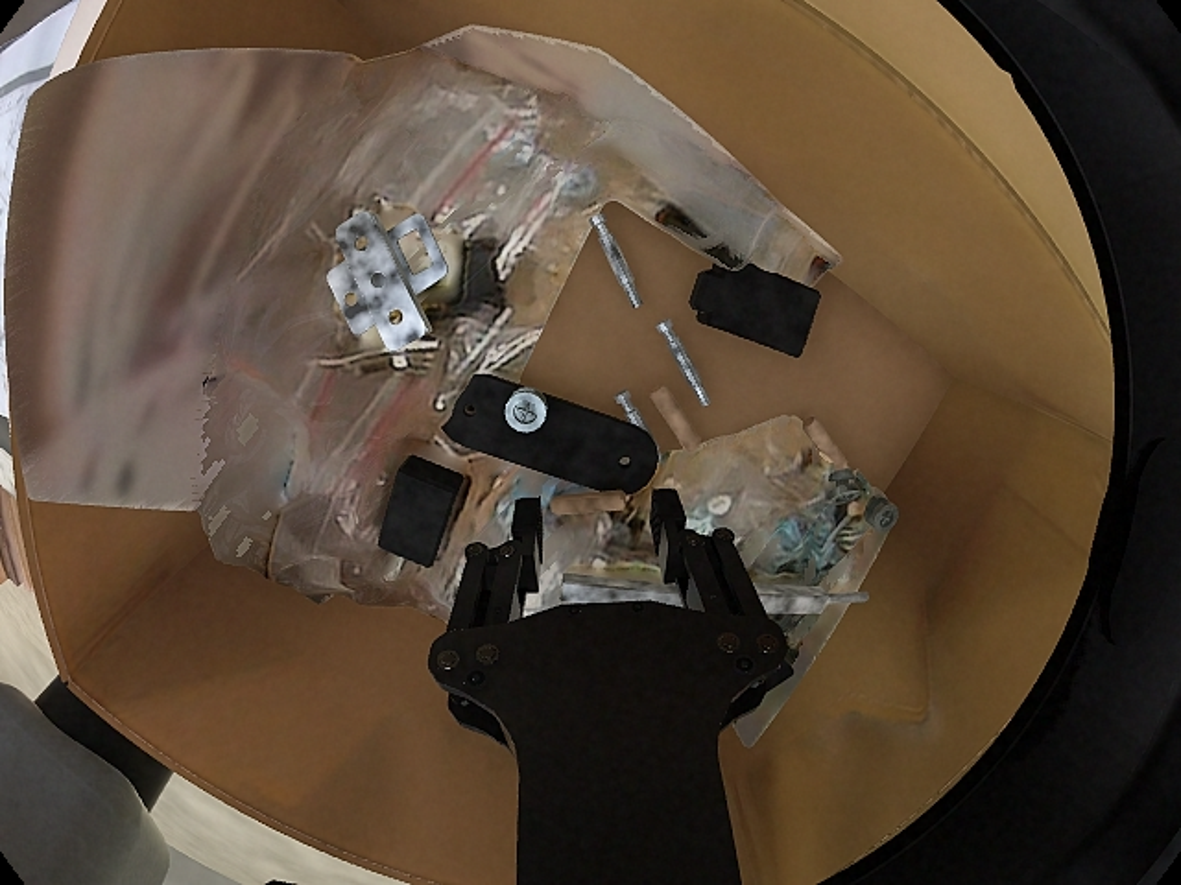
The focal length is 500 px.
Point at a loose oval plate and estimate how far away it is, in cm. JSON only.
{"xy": [565, 447], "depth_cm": 19.1}
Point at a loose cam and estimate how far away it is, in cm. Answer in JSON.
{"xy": [526, 399], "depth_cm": 17.4}
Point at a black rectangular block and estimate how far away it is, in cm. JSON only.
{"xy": [735, 312], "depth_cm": 17.2}
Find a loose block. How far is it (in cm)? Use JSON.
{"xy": [416, 520], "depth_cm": 17.7}
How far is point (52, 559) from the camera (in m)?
0.078
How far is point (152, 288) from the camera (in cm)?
9.6
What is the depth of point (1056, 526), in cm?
12.0
